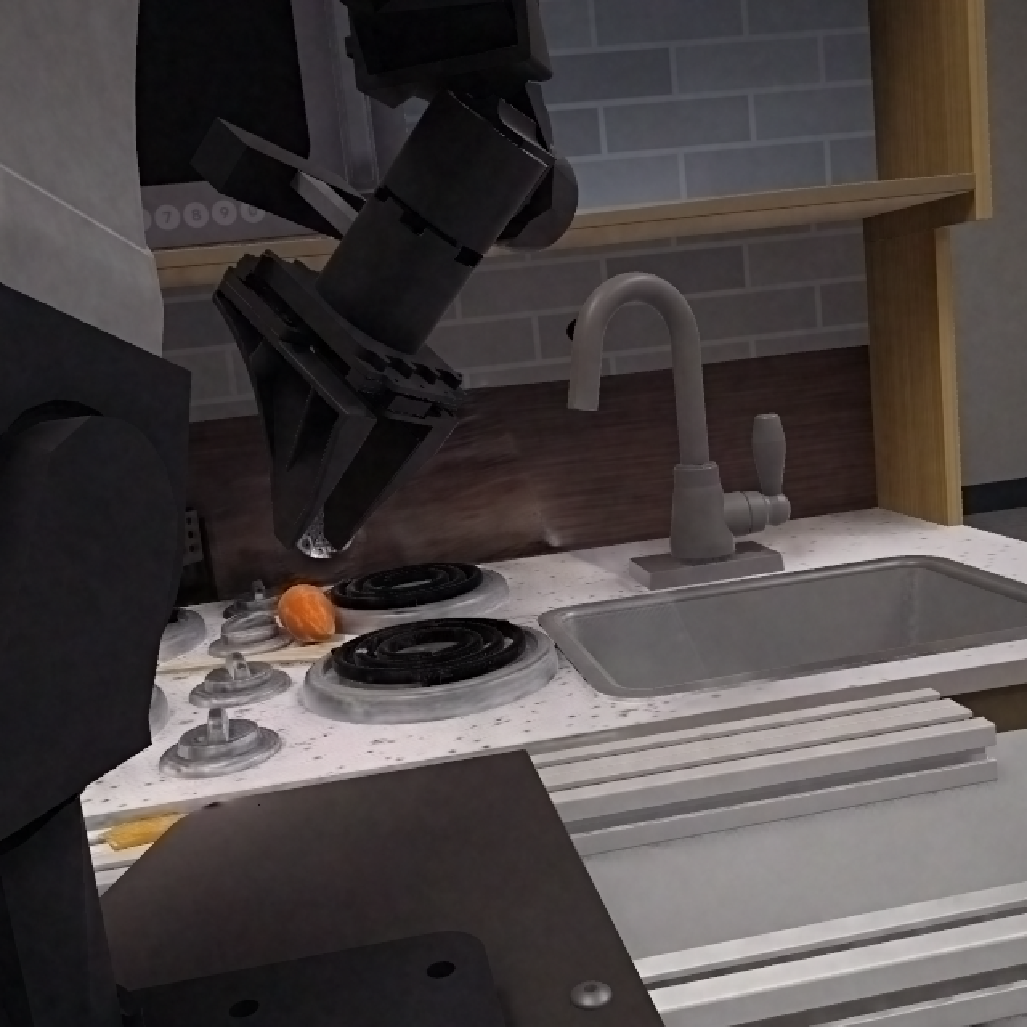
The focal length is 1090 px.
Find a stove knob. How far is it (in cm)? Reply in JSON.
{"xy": [227, 737], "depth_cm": 47.9}
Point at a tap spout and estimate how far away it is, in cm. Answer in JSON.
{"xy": [581, 353], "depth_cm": 66.7}
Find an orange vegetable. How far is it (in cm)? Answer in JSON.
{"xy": [296, 615], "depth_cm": 65.8}
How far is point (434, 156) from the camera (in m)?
0.46
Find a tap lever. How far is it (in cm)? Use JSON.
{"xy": [772, 445], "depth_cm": 72.1}
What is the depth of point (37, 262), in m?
0.18
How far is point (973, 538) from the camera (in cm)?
75.1
